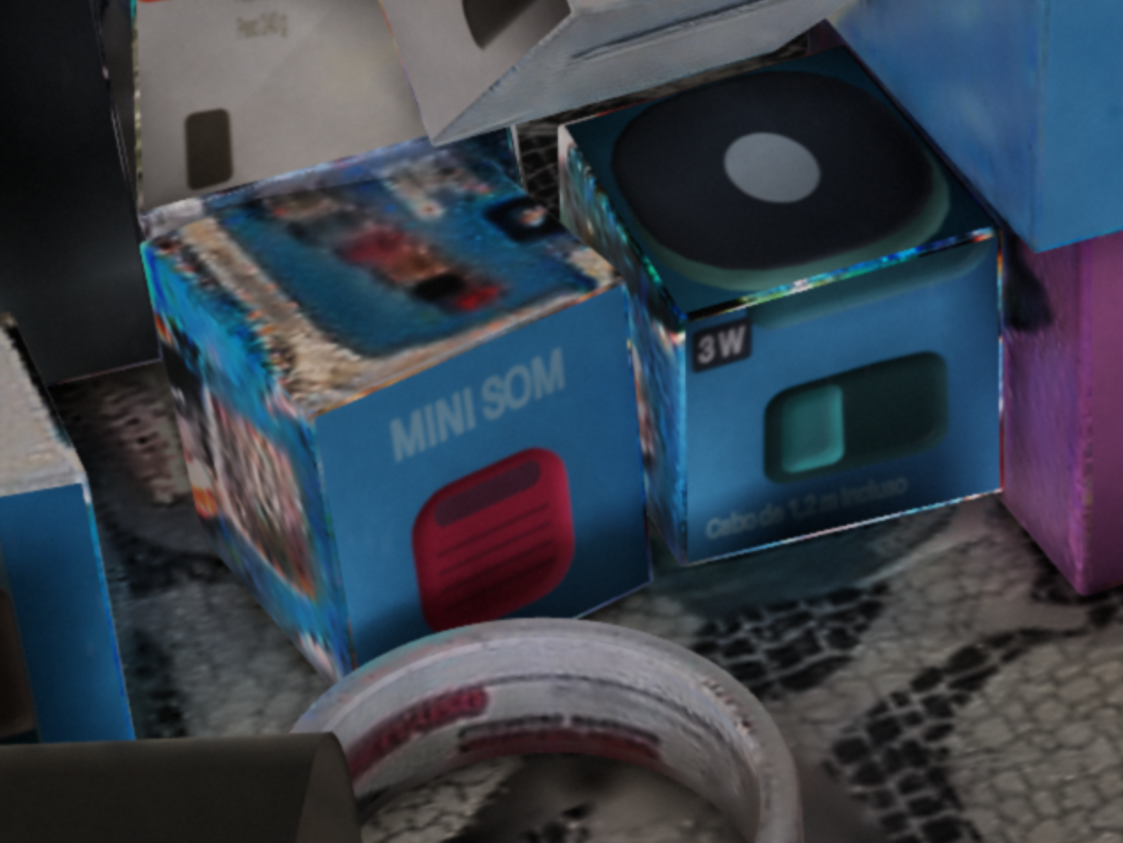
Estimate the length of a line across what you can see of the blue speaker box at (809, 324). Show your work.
True size ≈ 9.8 cm
Edges: (737, 74), (866, 523)
Size in the image = √((866 - 737)² + (523 - 74)²) = 467 px
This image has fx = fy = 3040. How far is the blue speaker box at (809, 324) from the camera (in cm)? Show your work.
Depth = focal length · true size / size in the image = 3040 · 9.8 / 467 = 63.8 cm
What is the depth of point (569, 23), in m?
0.541
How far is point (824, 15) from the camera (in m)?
0.604
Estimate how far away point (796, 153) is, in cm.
62.0
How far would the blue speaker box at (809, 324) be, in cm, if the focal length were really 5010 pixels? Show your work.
Depth = focal length · true size / size in the image = 5010 · 9.8 / 467 = 105.1 cm
